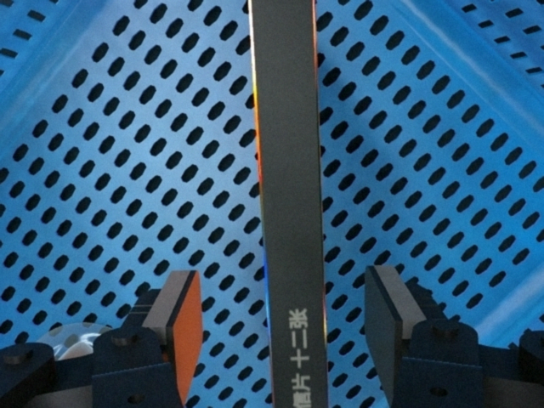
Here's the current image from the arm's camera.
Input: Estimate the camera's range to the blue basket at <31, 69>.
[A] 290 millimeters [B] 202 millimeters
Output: [B]
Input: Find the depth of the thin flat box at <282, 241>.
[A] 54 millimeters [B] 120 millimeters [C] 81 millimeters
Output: [B]
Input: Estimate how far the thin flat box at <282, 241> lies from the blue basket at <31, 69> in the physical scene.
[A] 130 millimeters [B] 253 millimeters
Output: [A]
